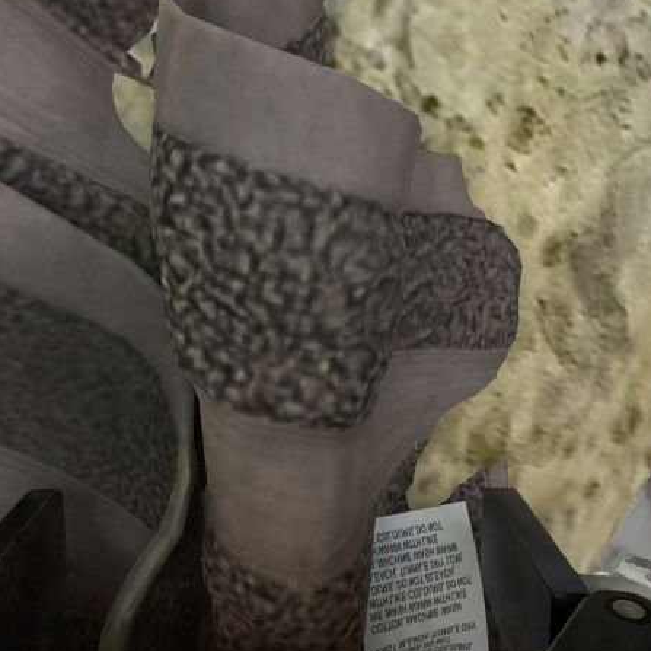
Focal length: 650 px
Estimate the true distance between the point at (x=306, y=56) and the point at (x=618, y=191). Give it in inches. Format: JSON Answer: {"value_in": 5.1}
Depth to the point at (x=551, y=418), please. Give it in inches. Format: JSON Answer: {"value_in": 8.7}
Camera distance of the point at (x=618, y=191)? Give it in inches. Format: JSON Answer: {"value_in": 8.3}
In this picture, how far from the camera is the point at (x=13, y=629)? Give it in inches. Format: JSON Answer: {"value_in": 4.3}
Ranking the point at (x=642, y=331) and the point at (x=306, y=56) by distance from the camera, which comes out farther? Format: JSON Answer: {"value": "point at (x=642, y=331)"}
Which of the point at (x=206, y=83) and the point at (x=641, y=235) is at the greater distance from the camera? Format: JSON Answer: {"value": "point at (x=641, y=235)"}
